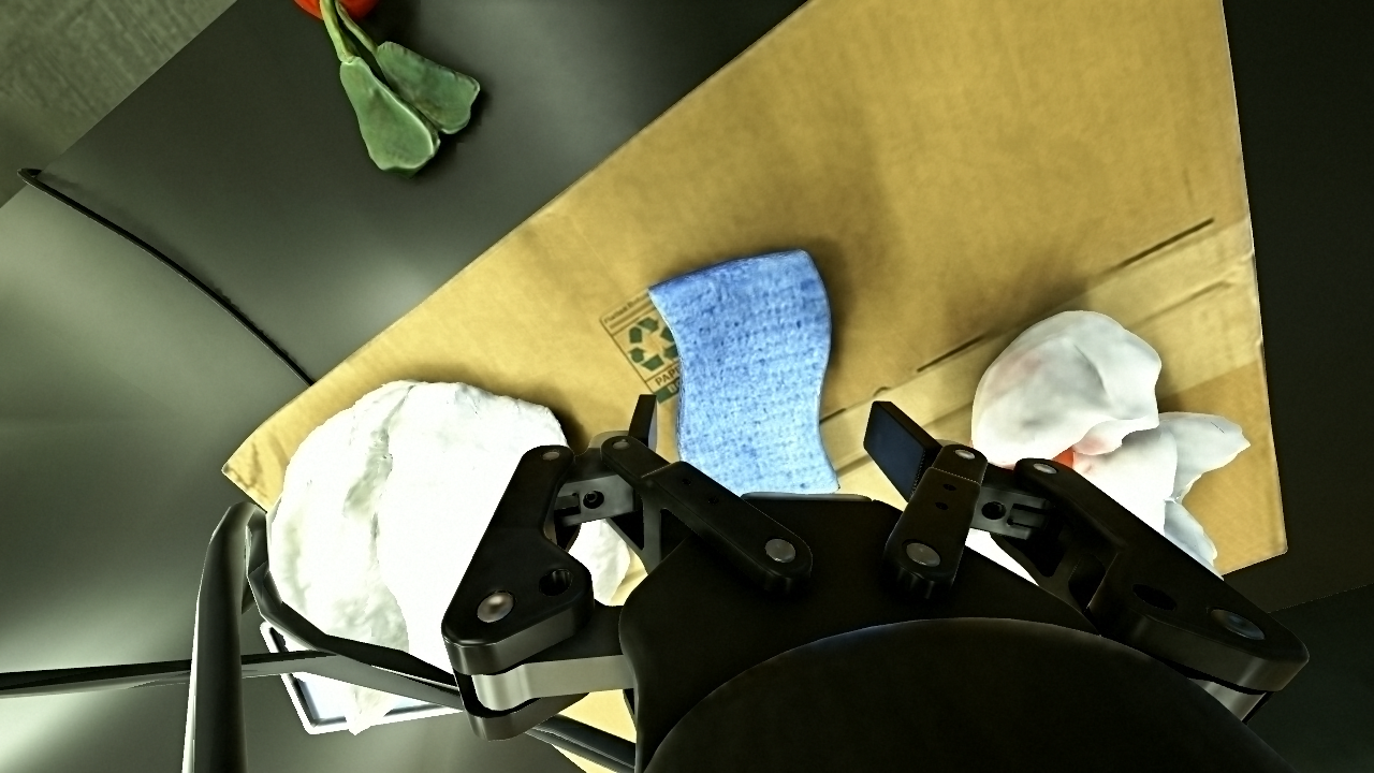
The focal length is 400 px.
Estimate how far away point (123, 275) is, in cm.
43.5
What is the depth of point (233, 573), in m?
0.08
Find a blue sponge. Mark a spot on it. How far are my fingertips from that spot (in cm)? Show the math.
Where the fingertips would meet: pixel (759, 407), depth: about 17.5 cm
Blue sponge: pixel (756, 320), depth: about 16.3 cm
Ahead = object depth - fingertip depth = 16.3 - 17.5 = -1.2 cm
Right of the fingertips: about -0.3 cm
Down from the fingertips: about -3.6 cm
Straight-line distance = sqrt(ahead^2 + right^2 + down^2) = sqrt((-1.2)^2 + (-0.3)^2 + (-3.6)^2) = 3.8 cm
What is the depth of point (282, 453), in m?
0.21
